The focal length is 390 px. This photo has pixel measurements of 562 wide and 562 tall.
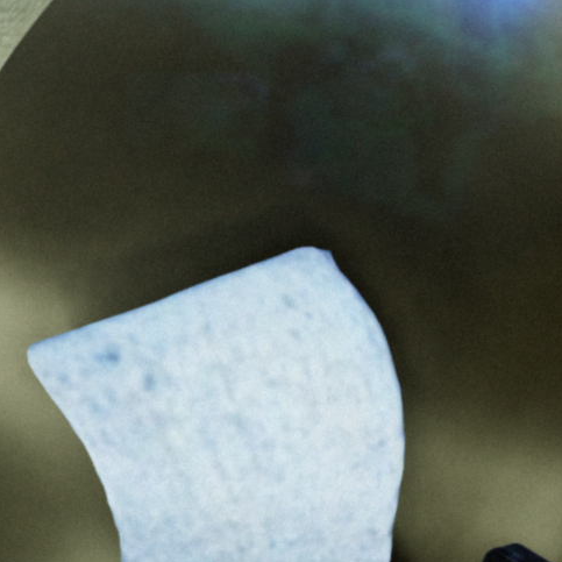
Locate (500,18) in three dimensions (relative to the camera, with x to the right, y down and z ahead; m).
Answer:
(0.108, -0.125, 0.139)

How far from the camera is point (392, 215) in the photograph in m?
0.106

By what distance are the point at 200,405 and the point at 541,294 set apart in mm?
110

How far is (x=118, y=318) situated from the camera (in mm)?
69

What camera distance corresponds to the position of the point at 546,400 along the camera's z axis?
0.104 metres

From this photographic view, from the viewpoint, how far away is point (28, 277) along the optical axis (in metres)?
0.087

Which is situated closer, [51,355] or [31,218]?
[51,355]

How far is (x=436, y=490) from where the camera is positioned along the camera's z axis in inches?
3.66

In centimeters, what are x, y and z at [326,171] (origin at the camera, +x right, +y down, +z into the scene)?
(1.3, -3.0, 10.5)

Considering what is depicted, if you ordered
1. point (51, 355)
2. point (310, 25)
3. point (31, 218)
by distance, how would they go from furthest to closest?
point (310, 25), point (31, 218), point (51, 355)

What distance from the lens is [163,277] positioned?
0.093 meters

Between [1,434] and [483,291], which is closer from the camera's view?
[1,434]

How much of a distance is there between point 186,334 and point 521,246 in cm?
10.7

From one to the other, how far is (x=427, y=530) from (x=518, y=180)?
113mm

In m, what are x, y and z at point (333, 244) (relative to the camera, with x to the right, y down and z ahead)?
(0.014, -0.009, 0.101)

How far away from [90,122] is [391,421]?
109 mm

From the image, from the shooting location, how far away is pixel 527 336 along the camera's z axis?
106mm

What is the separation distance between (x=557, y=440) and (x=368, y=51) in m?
0.142

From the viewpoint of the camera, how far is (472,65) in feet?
0.412

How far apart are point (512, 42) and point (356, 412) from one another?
17.4 centimetres

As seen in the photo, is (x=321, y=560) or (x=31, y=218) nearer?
(x=321, y=560)

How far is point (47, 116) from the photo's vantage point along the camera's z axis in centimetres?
9.7

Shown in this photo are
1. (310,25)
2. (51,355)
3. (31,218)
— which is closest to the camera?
(51,355)
